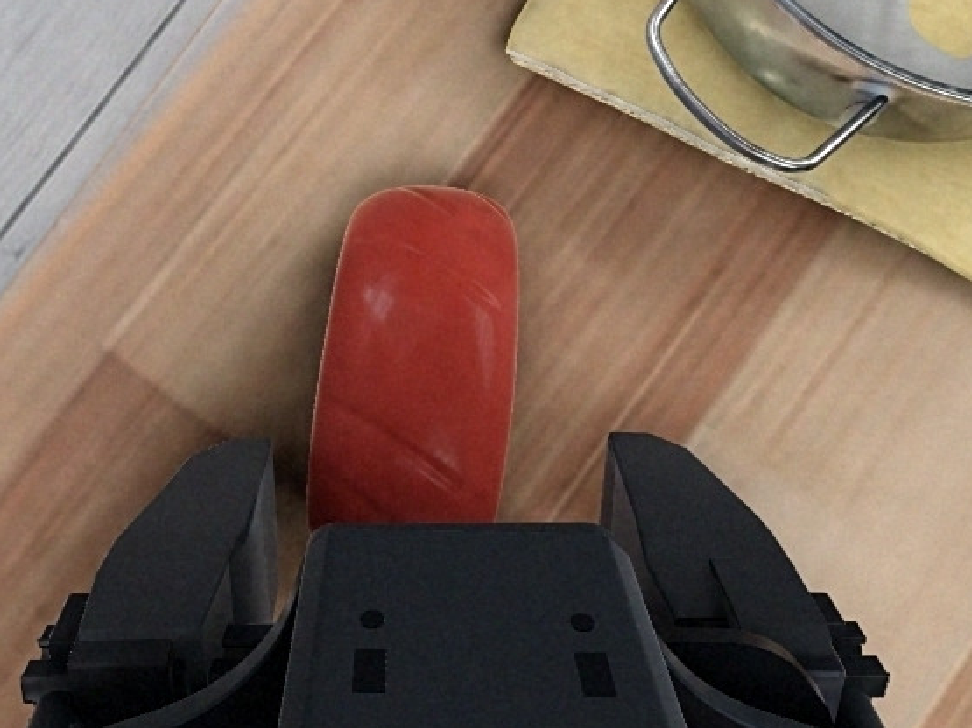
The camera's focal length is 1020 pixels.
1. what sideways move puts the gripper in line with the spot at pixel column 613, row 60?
Right: 3.1 centimetres.
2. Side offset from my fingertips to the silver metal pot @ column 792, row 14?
Right: 5.0 centimetres.
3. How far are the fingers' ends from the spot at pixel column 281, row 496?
2.9 centimetres.
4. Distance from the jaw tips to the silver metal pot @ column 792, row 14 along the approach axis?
1.7 centimetres.
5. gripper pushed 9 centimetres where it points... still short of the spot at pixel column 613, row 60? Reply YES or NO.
NO.
